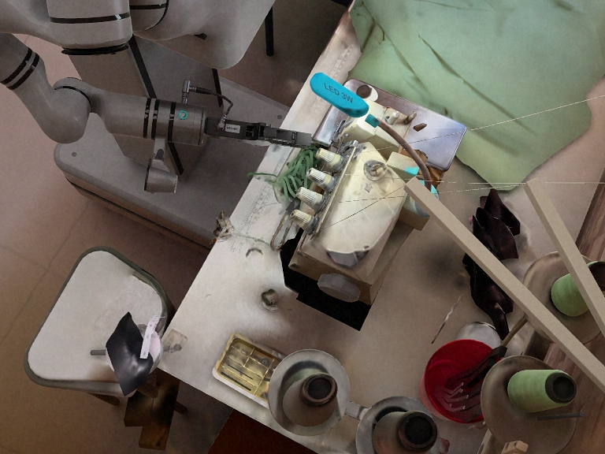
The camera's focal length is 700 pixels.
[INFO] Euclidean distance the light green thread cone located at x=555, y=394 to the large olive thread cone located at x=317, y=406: 27.5 cm
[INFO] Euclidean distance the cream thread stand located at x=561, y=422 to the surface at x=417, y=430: 17.4 cm
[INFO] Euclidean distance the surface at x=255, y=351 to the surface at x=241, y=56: 45.9 cm
